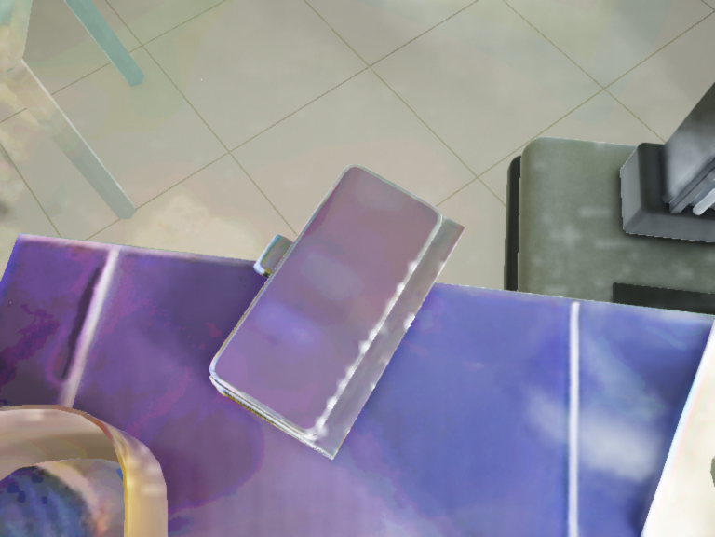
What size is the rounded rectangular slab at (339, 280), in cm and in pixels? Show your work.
Physical size ~ 16.7 cm
Opposite edges: (261, 418), (395, 184)
Size in pixels = sqrt((395 - 261)**2 + (418 - 184)**2) = 270 px
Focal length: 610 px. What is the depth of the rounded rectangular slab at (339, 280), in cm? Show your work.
Depth = focal length * physical size / size in pixels = 610 * 16.7 / 270 = 37.7 cm
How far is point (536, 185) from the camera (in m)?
1.06
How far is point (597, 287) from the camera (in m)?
0.98
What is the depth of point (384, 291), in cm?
37.3
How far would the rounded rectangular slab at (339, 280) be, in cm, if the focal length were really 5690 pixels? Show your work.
Depth = focal length * physical size / size in pixels = 5690 * 16.7 / 270 = 351.9 cm
